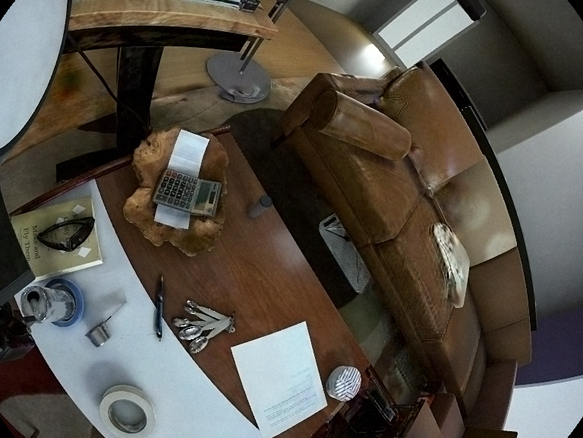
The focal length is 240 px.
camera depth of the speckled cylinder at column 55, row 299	23.4cm.
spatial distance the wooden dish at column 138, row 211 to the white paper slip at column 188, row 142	21.1cm.
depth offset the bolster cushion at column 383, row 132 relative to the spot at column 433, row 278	-18.1cm.
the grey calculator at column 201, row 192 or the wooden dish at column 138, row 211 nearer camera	The wooden dish.
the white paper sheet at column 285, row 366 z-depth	53.3cm.
